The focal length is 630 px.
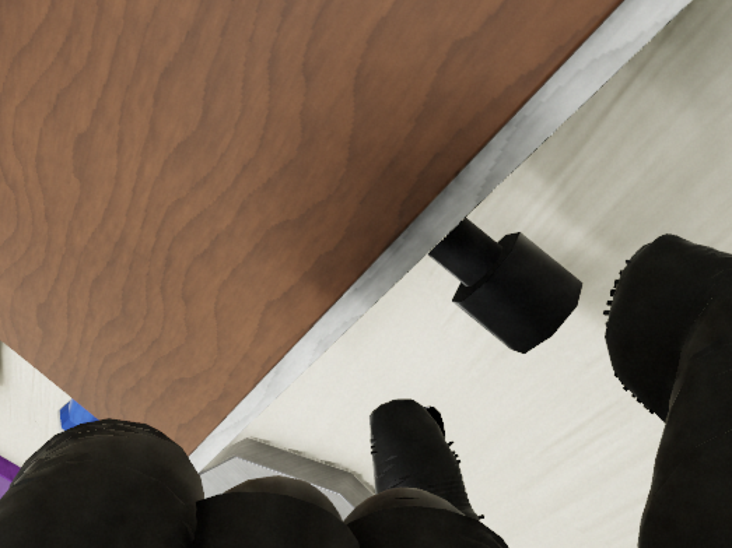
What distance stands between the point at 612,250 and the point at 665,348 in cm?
10.6

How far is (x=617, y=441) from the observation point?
0.222 metres

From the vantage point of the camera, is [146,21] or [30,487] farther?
[146,21]

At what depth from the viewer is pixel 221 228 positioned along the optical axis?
122 mm

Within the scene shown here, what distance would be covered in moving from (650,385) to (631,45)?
0.043 metres

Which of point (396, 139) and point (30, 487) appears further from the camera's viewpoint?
point (396, 139)

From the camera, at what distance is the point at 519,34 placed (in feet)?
0.274

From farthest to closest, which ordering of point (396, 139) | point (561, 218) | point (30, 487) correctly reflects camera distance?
point (561, 218)
point (396, 139)
point (30, 487)

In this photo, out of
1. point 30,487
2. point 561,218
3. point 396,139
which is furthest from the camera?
point 561,218

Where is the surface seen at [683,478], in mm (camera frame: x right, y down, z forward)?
(29, 19, 62)

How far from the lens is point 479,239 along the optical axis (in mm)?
141

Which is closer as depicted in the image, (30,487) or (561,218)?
(30,487)

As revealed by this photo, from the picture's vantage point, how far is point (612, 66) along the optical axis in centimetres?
8.6

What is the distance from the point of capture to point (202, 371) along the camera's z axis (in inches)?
5.96

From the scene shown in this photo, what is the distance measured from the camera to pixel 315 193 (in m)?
0.109

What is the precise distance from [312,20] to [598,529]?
8.93 inches

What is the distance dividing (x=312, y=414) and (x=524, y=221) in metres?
0.137

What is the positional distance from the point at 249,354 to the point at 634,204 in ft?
0.352

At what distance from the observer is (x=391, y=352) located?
0.239 meters

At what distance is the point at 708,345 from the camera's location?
0.074 m

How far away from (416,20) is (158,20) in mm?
43

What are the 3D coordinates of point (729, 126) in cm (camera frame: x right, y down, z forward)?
(8.1, -3.3, 15.8)

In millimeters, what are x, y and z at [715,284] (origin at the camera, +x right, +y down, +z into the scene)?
(41, 1, 82)
